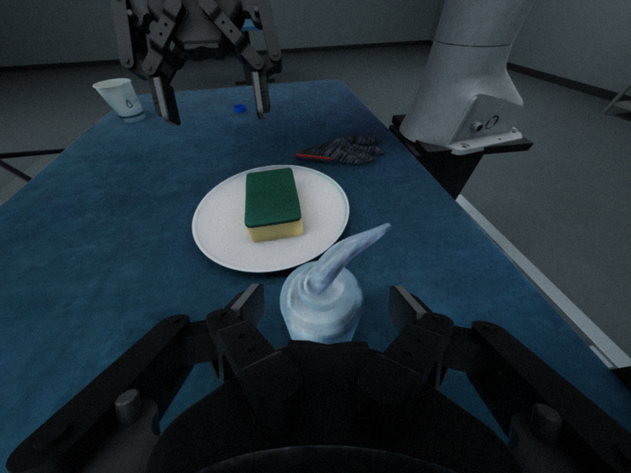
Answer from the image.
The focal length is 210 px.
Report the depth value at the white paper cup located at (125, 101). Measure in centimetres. Estimated at 49.1 centimetres.
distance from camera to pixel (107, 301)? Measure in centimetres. Around 21.8 centimetres.
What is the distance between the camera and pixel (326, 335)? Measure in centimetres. Its depth is about 11.9 centimetres.
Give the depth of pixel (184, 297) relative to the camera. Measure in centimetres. Around 21.9 centimetres.
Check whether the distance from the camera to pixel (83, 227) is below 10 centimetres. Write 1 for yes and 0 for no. 0
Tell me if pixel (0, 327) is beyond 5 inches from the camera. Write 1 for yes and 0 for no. 1
